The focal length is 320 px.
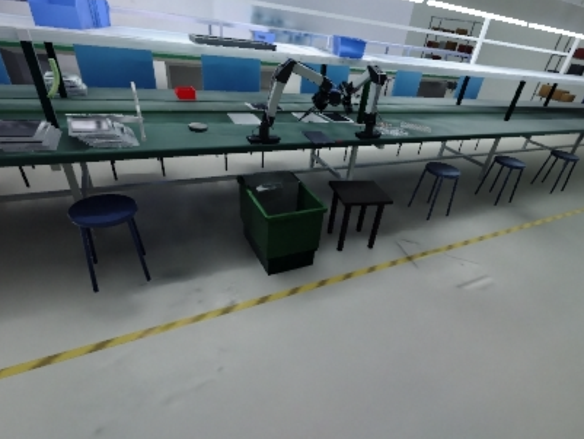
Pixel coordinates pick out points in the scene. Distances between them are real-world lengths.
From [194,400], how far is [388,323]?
1070 millimetres

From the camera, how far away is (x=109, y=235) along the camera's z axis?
7.607 ft

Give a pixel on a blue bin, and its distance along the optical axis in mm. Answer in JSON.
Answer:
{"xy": [53, 15], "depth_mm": 1788}

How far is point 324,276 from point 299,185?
634 mm

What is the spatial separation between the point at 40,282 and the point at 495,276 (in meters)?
2.898

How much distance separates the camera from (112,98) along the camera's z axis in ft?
8.354

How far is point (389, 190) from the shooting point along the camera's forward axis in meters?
3.343

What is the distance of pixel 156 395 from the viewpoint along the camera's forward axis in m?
1.385

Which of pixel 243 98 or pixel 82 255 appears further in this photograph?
pixel 243 98

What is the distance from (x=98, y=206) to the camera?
5.922 feet

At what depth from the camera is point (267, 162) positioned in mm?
3659

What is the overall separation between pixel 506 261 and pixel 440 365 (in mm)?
1317

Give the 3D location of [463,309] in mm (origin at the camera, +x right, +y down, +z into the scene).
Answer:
(1090, 570, 1925)

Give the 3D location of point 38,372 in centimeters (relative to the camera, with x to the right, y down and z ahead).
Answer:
(-107.2, 65.6, 145.6)

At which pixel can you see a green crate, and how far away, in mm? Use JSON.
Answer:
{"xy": [300, 237], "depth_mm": 2007}

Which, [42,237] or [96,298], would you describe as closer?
[96,298]

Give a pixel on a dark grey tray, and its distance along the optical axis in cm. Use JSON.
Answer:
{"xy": [203, 41], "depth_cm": 198.7}

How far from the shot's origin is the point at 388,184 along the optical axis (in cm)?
346.6

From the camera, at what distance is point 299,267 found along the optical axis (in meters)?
2.161

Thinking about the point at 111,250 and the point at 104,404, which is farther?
the point at 111,250
